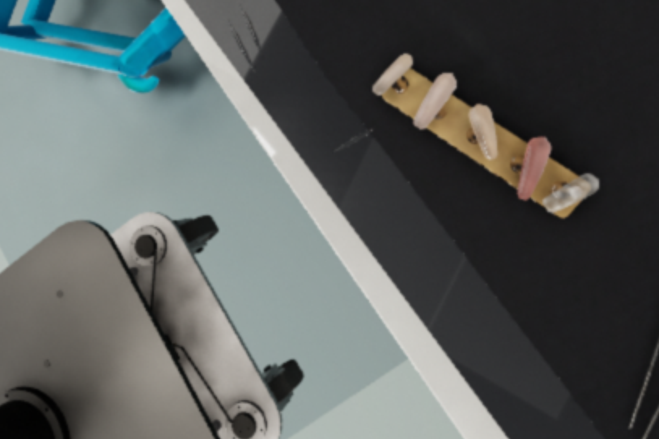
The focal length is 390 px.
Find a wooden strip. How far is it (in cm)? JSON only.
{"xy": [442, 117], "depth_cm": 20.5}
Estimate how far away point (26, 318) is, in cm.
69.6
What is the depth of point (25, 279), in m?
0.70
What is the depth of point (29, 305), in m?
0.70
